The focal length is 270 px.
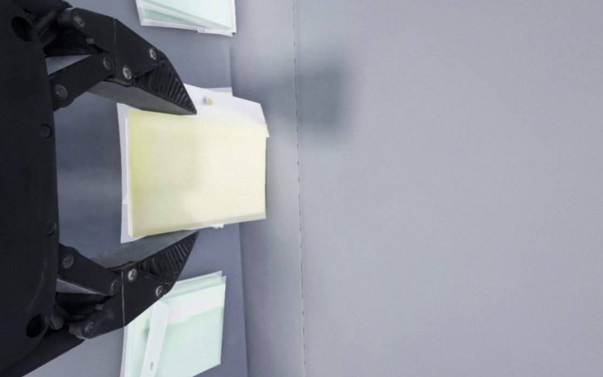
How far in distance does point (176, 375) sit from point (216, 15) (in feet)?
1.010

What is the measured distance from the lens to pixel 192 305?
9.04 inches

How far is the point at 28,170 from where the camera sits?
5.7 centimetres

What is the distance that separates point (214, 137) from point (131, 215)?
0.075 m

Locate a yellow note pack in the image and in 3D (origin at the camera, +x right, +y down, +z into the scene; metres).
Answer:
[185, 183], at (-0.083, -0.004, 0.177)

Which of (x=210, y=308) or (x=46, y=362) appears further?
(x=210, y=308)

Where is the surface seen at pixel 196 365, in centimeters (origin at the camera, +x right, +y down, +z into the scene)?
(-9.9, 15.6, 23.7)

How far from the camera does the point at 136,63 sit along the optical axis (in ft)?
0.370

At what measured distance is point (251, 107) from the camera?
0.743 ft

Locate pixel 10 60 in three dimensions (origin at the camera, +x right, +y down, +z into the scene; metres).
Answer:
(-0.064, -0.028, 0.053)

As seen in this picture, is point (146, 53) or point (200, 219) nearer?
point (146, 53)

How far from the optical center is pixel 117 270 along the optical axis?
0.351 ft

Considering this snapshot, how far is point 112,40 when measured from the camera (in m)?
0.099

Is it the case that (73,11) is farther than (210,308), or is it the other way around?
(210,308)

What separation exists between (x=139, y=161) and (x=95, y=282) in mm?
83

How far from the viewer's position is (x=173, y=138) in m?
0.169

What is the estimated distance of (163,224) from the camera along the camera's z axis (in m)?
0.168

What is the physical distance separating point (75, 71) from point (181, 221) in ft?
0.366
